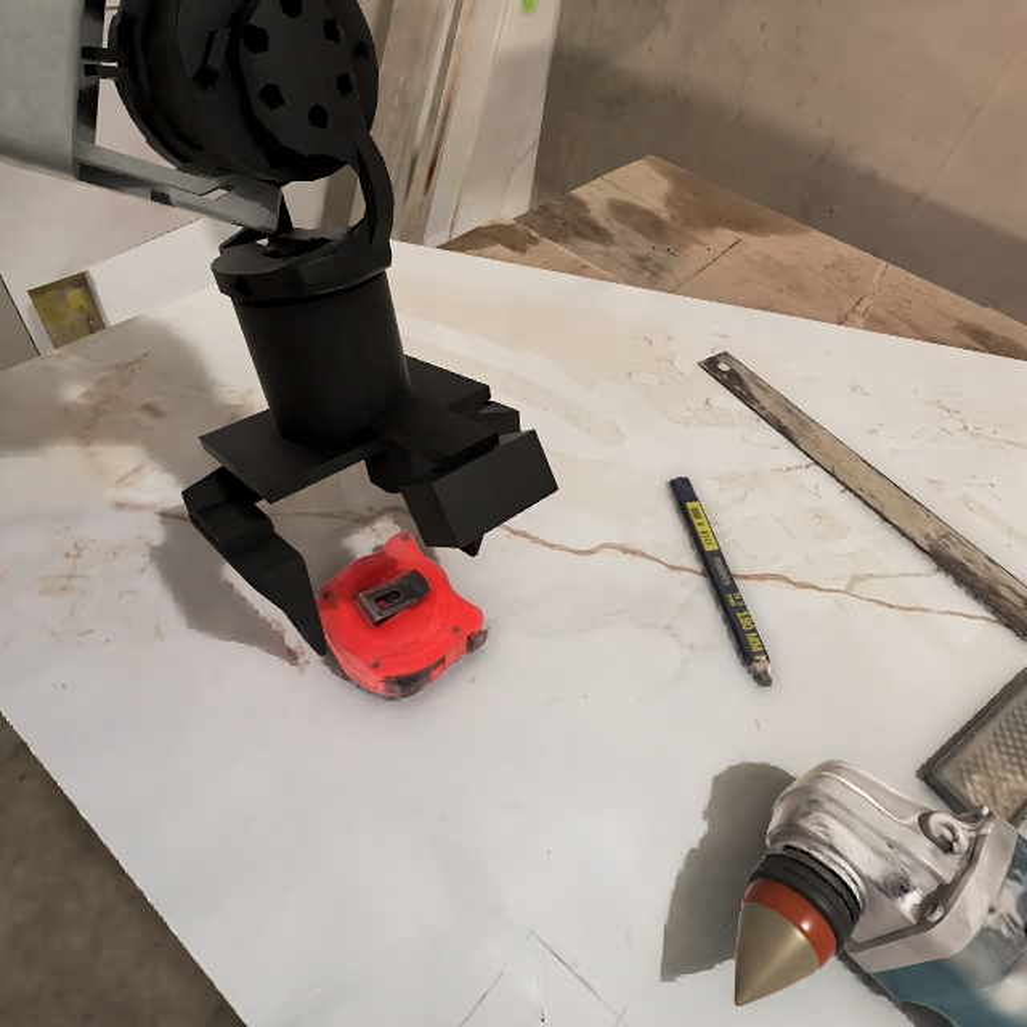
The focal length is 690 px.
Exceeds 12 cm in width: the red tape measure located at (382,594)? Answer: No.
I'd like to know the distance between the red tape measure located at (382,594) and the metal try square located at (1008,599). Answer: About 38.9 cm.
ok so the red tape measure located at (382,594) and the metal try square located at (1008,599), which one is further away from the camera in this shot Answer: The metal try square.
